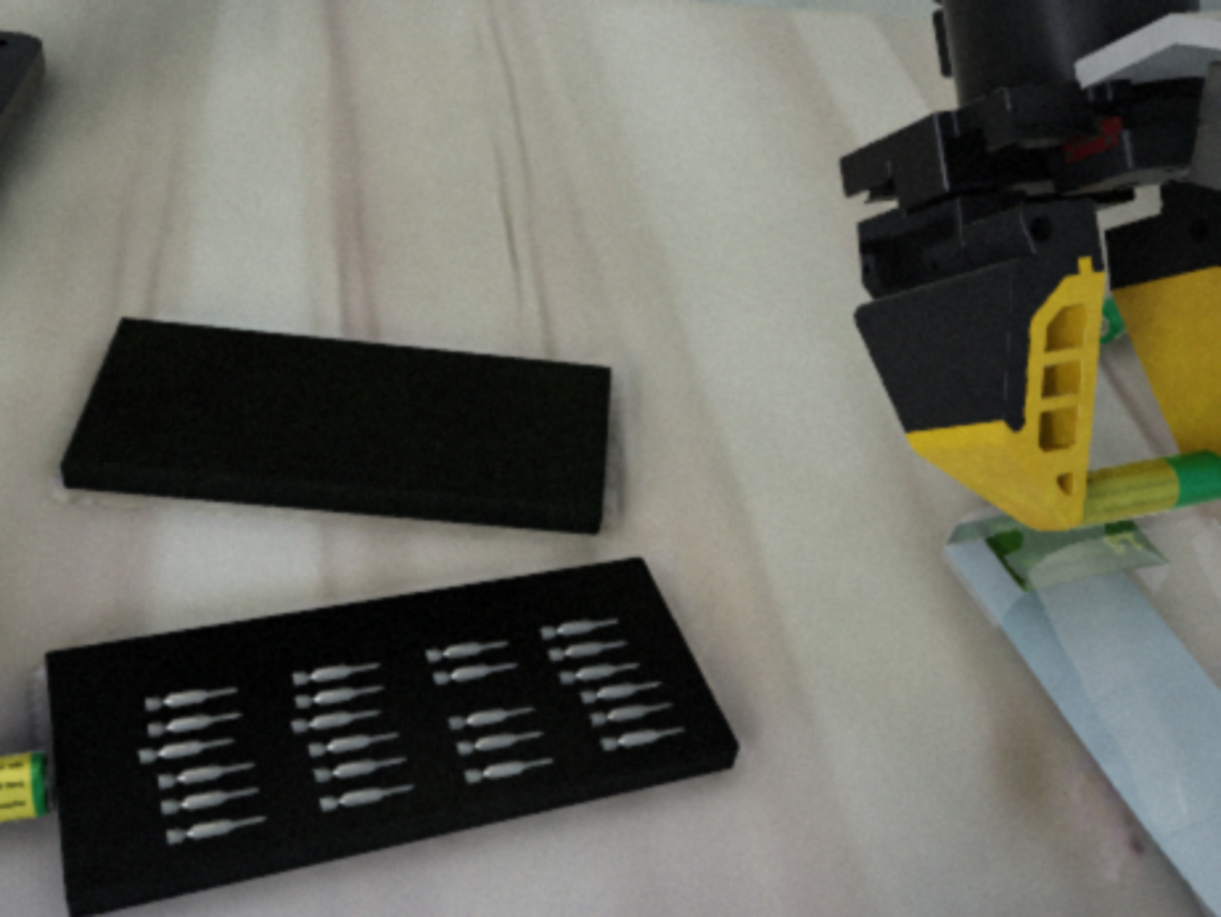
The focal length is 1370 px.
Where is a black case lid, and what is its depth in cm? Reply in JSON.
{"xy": [500, 447], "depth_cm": 37.5}
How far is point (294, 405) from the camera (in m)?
0.378
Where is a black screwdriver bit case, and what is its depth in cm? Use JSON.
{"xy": [228, 770], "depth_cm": 29.2}
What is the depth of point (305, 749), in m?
0.299
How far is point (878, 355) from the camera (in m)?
0.336
